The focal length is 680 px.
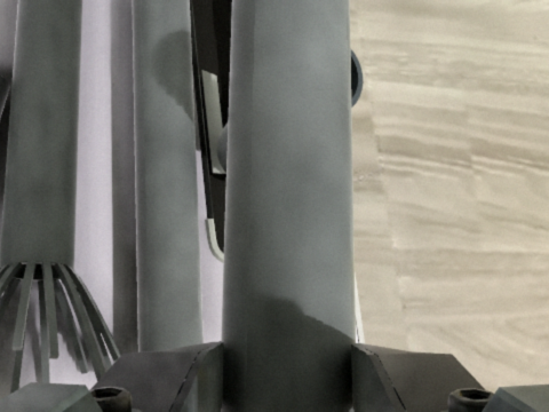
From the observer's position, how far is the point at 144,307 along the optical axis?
22.6 cm

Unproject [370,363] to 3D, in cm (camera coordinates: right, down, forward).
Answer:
(1.4, 2.3, 9.9)

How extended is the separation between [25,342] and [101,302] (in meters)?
0.027

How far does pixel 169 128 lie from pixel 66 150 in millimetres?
37

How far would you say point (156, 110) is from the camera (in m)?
0.240

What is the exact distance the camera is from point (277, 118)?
133 millimetres

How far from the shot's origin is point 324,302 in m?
0.125

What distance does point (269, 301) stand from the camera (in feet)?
0.405

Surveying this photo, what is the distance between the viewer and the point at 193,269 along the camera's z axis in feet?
0.758

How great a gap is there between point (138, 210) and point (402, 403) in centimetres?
16.9

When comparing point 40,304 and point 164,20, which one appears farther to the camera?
point 164,20

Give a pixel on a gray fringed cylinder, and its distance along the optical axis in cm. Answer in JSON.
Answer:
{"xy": [25, 227], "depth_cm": 20.4}

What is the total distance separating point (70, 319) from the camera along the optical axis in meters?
0.224

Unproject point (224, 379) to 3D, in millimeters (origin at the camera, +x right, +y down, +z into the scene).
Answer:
(-9, 32, 127)

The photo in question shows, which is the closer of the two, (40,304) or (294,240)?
(294,240)

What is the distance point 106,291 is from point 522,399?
202 millimetres

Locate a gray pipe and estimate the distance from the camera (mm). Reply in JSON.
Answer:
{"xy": [161, 277], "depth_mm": 225}

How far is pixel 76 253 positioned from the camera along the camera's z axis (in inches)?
9.44

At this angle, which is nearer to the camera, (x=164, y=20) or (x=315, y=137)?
(x=315, y=137)
